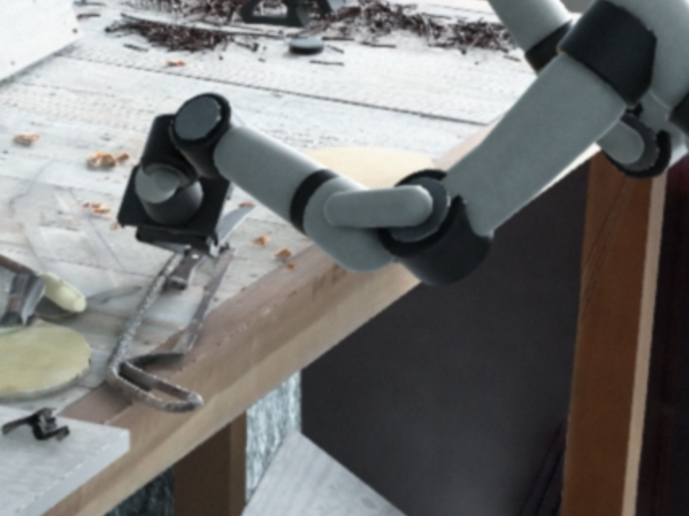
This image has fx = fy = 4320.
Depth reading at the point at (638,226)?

508 cm

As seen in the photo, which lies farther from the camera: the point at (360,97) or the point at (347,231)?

the point at (360,97)

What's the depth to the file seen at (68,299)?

409 cm

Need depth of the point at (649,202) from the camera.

507 cm

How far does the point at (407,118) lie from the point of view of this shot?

470 cm

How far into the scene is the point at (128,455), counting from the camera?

390 cm

